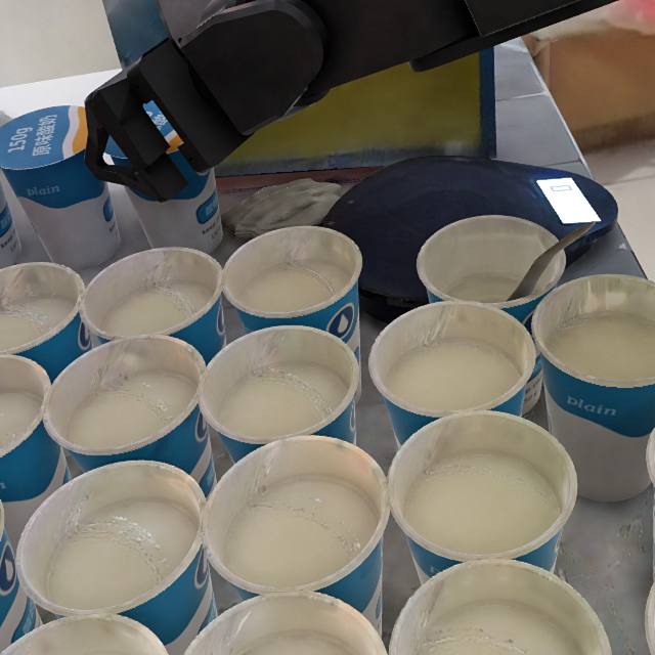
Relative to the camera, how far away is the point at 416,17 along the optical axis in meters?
0.403

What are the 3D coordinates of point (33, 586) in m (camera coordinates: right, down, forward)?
(-0.109, 0.096, 0.356)

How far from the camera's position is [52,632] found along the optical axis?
33.9cm

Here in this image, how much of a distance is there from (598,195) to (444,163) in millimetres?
100

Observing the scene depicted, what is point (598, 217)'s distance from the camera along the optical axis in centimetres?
57.7

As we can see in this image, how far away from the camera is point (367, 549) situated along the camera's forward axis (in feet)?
1.127

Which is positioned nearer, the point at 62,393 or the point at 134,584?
the point at 134,584

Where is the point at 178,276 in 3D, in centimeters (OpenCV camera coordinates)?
(-7.9, -2.7, 50.8)

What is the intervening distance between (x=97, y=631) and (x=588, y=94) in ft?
5.915

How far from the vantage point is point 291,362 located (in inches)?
17.76

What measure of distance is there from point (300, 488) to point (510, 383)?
4.13 inches

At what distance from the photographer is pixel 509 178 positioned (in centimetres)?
61.0

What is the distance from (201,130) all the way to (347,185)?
199 millimetres

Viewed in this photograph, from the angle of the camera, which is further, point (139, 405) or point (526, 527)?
point (139, 405)

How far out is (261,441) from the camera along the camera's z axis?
1.281ft

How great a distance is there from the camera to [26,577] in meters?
0.355

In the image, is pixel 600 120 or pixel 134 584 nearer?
pixel 134 584
